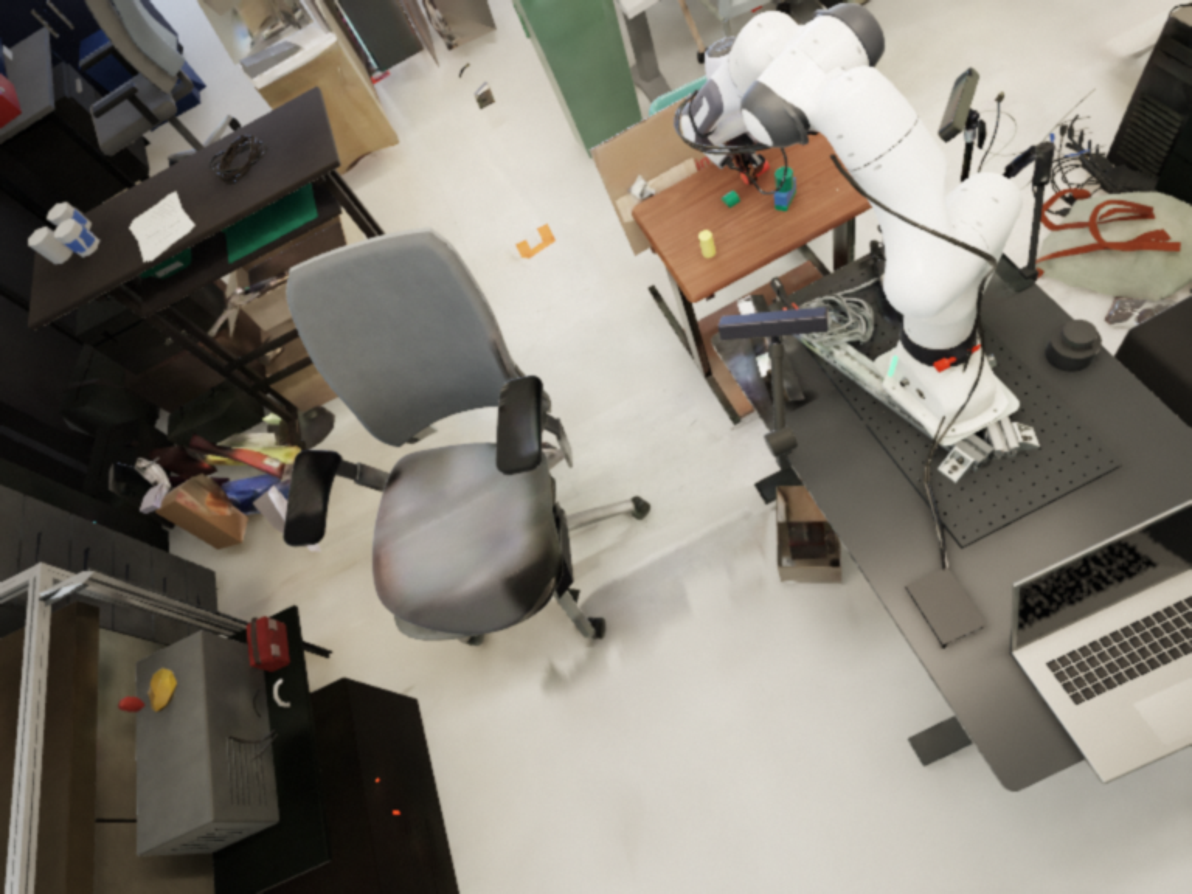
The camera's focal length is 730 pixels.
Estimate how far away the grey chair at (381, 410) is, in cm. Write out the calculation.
Actual span ~ 90.5 cm
Edges: (287, 286), (536, 613)
Span in the image = sqrt((536 - 287)**2 + (613 - 286)**2) = 411 px
Depth = focal length * actual span / span in the image = 730 * 90.5 / 411 = 160.7 cm
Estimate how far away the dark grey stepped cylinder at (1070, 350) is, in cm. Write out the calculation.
Actual span ~ 9.8 cm
Edges: (1061, 370), (1086, 320)
Span in the image = sqrt((1086 - 1061)**2 + (370 - 320)**2) = 56 px
Depth = focal length * actual span / span in the image = 730 * 9.8 / 56 = 127.8 cm
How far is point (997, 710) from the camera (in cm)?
114.4
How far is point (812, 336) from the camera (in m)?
1.47
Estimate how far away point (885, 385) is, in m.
1.38
